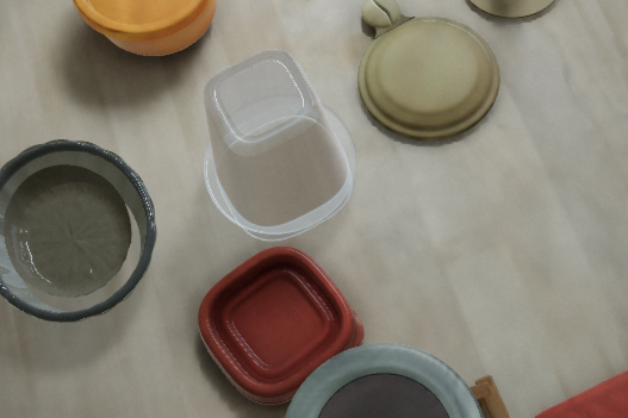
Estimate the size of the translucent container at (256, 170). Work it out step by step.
Physical size ≈ 7.4 cm
Edges: (205, 179), (335, 114)
Apparent size = √((335 − 205)² + (179 − 114)²) = 145 px
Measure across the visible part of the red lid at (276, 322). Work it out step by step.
Physical size ≈ 6.7 cm
Edges: (220, 368), (331, 279)
Apparent size = √((331 − 220)² + (368 − 279)²) = 142 px
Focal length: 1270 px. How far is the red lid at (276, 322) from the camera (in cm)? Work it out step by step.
Distance = focal length × physical size / apparent size = 1270 × 6.7 / 142 = 59.9 cm
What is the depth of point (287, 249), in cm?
61.8
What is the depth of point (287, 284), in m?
0.617
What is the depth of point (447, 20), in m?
0.683
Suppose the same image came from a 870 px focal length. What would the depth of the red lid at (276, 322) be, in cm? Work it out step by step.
Distance = focal length × physical size / apparent size = 870 × 6.7 / 142 = 41.0 cm
